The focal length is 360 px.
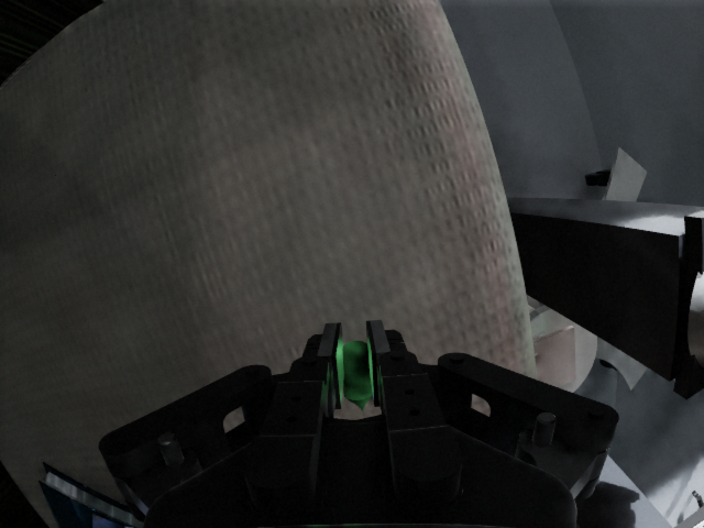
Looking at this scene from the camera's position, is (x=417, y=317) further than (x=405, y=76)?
Yes

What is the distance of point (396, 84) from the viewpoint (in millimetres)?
192

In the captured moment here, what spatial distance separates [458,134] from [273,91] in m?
0.112

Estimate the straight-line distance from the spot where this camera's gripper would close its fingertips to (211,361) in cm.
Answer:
12.1

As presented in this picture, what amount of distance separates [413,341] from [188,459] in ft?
0.542

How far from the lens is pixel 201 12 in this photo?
0.181m

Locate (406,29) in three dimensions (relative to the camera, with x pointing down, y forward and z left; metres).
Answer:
(-0.142, 0.186, -0.033)

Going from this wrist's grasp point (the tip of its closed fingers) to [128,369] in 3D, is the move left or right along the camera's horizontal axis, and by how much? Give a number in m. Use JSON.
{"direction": "left", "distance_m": 0.166}

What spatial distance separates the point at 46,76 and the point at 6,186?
96mm

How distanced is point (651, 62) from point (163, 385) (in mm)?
1609

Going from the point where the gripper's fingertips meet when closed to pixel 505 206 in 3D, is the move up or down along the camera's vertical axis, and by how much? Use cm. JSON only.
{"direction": "up", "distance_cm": 7.2}

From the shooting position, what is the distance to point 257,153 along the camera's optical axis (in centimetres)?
19.9

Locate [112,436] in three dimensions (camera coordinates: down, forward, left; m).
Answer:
(0.042, 0.068, 0.058)

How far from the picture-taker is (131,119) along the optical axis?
193mm

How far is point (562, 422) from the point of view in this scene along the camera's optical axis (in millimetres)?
69

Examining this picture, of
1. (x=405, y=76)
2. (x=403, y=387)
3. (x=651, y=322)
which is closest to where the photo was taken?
(x=403, y=387)

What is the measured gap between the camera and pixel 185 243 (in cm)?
20.8

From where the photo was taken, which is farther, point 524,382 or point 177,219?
point 177,219

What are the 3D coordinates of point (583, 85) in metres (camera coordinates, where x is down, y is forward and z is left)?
(-0.563, 0.878, -0.729)

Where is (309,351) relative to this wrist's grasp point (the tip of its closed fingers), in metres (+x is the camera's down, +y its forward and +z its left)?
(-0.003, -0.017, 0.018)

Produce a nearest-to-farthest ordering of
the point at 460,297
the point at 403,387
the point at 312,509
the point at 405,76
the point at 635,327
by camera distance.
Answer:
1. the point at 312,509
2. the point at 403,387
3. the point at 405,76
4. the point at 460,297
5. the point at 635,327

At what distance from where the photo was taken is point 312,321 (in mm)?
217

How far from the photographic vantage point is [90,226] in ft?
0.671

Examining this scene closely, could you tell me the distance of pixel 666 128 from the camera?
2.935ft

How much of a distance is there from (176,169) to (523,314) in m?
0.242

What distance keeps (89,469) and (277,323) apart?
264mm
